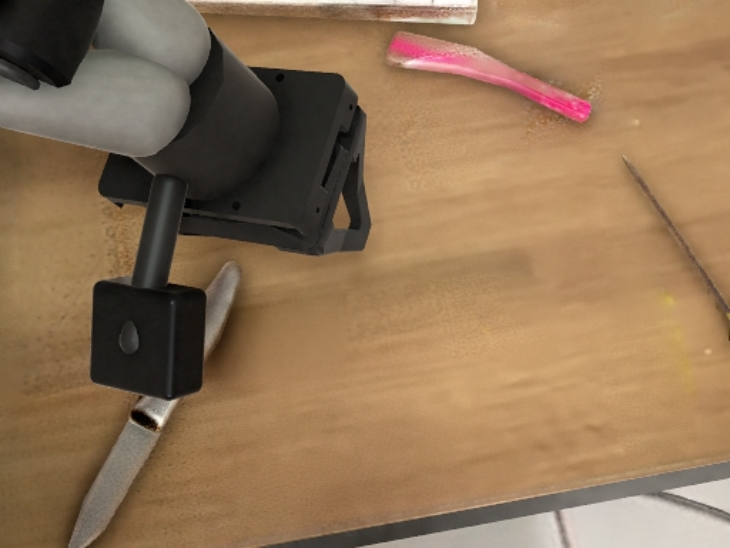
Query: Measure the pink bar located at (451,60) to the silver knife located at (151,424), straight line. Answer in inches.
Result: 11.5 inches
Query: Could you estimate how far the silver knife located at (151,424) is from the camera in inches?
Result: 27.7 inches
Query: Estimate, in the real 3D scene, the distance from the surface at (253,16) to the surface at (52,190). Answer in inches.
Result: 6.8 inches
Query: From the surface at (411,475), how far is the surface at (598,417) in inches?
Result: 4.4 inches
Query: Quick one: depth of the surface at (253,16) in inches?
Result: 32.5 inches
